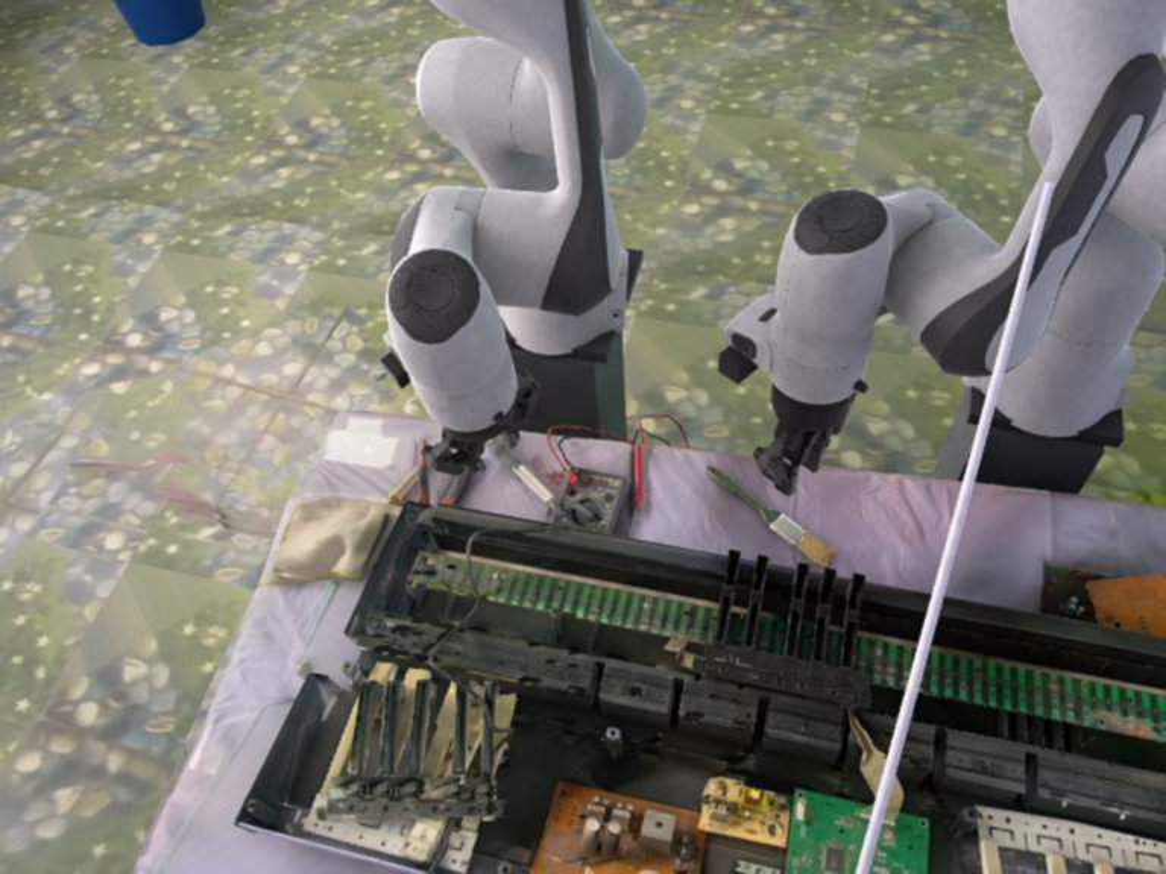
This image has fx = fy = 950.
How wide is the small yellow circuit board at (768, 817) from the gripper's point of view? I'd put it at 44 millimetres.
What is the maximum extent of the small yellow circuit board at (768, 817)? close to 81 millimetres
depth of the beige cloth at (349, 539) Roughly 1083 millimetres.
